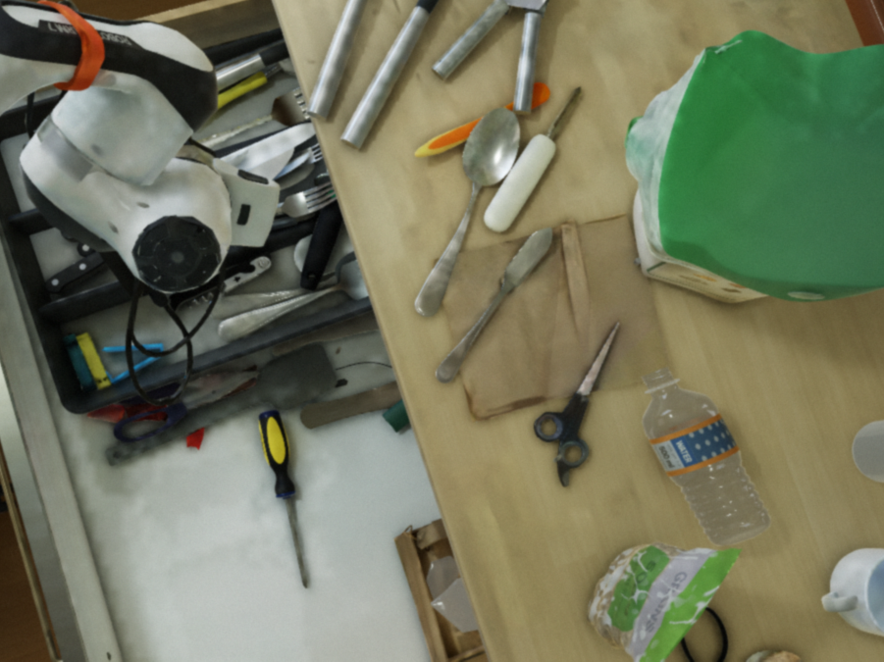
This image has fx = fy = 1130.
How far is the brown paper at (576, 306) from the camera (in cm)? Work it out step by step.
Real size ≈ 18.1 cm
Edge pixels: (479, 330), (650, 289)
Size in pixels = √((650 − 479)² + (330 − 289)²) = 176 px
Distance from the camera = focal length × real size / size in pixels = 1130 × 18.1 / 176 = 116.2 cm
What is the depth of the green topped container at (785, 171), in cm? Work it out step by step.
Real size ≈ 21.8 cm
Edge pixels: (793, 47), (796, 300)
Size in pixels = √((796 − 793)² + (300 − 47)²) = 253 px
Distance from the camera = focal length × real size / size in pixels = 1130 × 21.8 / 253 = 97.4 cm
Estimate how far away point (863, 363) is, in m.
1.171
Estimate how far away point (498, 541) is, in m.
1.083
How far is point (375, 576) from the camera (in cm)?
125.0
